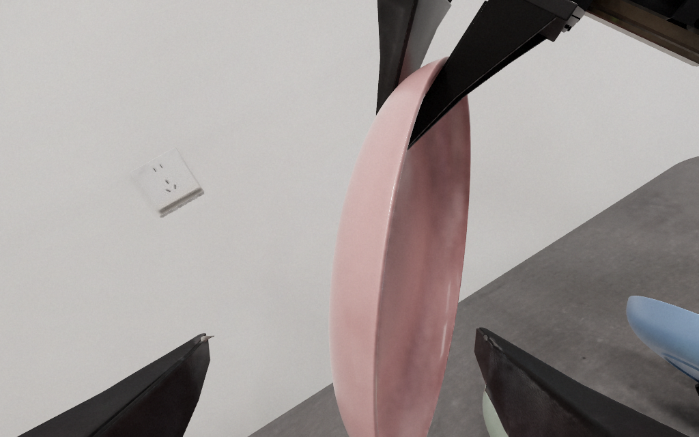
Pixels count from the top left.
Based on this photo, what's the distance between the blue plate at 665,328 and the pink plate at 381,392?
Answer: It's about 210 mm.
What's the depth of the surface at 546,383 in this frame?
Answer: That's 86 mm.
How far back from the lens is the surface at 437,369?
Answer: About 240 mm.
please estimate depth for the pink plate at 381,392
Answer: About 192 mm from the camera.
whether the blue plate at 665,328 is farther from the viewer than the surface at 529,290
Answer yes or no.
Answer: no
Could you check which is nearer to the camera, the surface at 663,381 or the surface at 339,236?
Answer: Pretty sure it's the surface at 339,236.
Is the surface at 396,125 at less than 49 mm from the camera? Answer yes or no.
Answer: no
